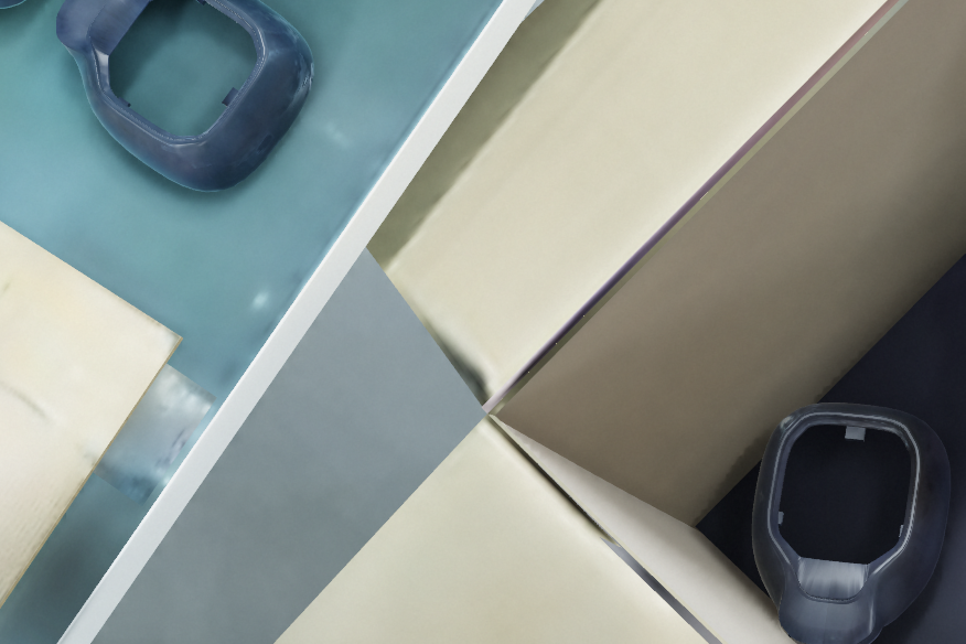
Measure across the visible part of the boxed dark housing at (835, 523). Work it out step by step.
Real size ≈ 9.0 cm
Opposite edges: (752, 523), (947, 523)
Apparent size = 947 - 752 = 195 px
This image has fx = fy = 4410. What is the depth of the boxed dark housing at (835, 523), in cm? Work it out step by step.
Distance from the camera = focal length · real size / apparent size = 4410 · 9.0 / 195 = 203.5 cm
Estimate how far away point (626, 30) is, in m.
1.985
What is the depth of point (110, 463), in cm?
195.0
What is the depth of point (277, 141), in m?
1.972
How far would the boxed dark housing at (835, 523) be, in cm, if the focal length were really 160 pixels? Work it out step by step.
Distance from the camera = focal length · real size / apparent size = 160 · 9.0 / 195 = 7.4 cm
